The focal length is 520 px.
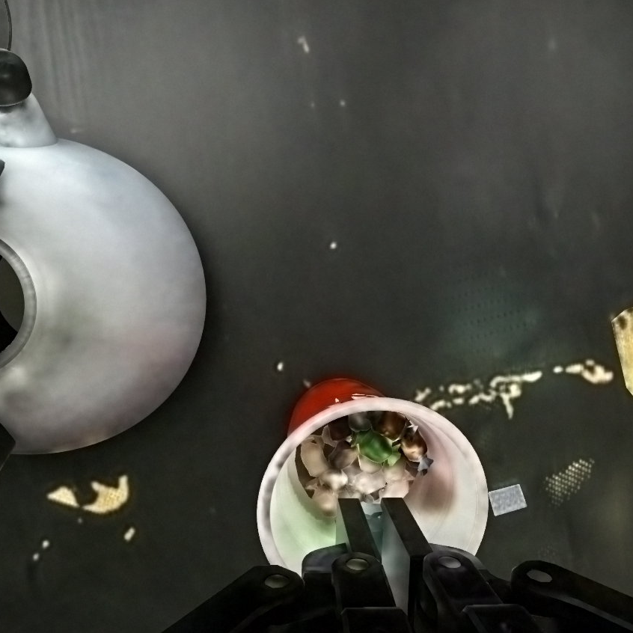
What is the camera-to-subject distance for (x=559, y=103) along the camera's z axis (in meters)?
0.270

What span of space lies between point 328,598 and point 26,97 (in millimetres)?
186

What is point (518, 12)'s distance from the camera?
0.266 metres

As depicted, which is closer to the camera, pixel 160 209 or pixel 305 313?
pixel 160 209

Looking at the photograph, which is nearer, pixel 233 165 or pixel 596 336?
pixel 233 165

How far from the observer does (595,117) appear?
0.272m

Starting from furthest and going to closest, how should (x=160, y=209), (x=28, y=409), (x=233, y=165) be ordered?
(x=233, y=165) → (x=160, y=209) → (x=28, y=409)

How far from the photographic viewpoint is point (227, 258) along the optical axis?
260mm

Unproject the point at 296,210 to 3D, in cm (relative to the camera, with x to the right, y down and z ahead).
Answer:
(-1.0, -5.3, 26.2)

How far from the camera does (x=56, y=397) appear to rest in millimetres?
180

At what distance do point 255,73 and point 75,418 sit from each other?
17.9cm

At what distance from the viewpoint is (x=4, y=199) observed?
0.556 feet

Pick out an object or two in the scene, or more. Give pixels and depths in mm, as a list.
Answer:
- green sweet [378, 444]: 199 mm
- dark brown sweet [342, 427]: 200 mm

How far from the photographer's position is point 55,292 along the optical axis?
16.9 cm

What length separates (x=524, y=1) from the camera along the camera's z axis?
26.6 cm

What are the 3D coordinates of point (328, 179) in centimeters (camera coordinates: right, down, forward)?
(0.6, -6.8, 26.2)

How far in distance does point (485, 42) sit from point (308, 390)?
0.196m

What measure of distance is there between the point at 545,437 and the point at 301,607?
21.5cm
